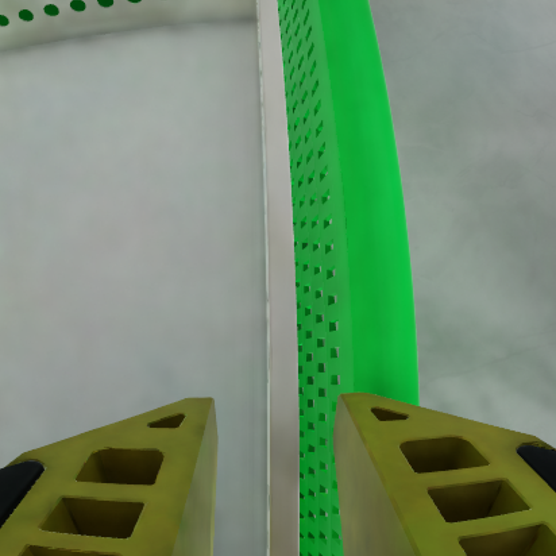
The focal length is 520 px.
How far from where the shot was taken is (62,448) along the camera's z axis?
0.217 ft

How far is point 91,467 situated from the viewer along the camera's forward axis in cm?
6.5

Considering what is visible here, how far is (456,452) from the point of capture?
0.230 feet

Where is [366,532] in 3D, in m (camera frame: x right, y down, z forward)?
(0.013, 0.035, 0.066)

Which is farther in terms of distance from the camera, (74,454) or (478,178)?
(478,178)

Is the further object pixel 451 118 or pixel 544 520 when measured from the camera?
pixel 451 118

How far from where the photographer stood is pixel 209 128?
0.212 meters

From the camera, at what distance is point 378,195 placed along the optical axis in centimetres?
12.5

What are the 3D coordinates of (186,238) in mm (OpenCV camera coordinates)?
(-35, -15, 195)

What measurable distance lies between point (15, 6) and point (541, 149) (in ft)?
0.906

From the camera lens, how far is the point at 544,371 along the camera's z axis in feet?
0.710

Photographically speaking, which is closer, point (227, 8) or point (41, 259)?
point (41, 259)

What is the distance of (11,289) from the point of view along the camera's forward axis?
19.0 centimetres

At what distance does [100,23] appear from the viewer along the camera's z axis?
0.229 m

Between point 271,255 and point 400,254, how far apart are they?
35 mm

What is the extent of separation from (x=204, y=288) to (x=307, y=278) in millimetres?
43

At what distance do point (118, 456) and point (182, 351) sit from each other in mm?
112
